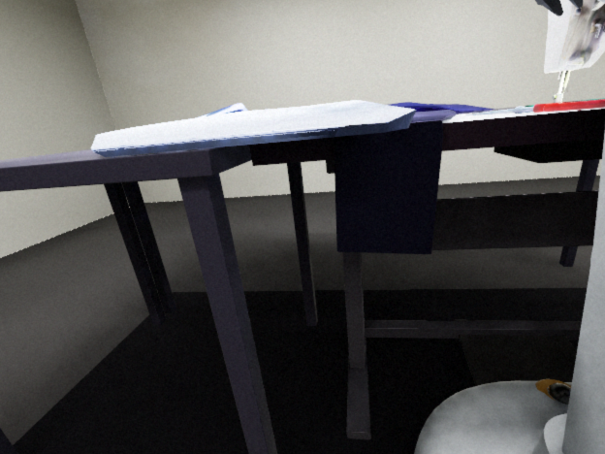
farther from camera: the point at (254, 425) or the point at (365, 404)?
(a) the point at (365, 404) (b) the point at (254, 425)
(a)
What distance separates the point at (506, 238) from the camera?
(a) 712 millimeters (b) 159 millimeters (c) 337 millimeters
(a)
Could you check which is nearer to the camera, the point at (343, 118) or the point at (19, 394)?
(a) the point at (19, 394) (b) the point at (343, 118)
(b)
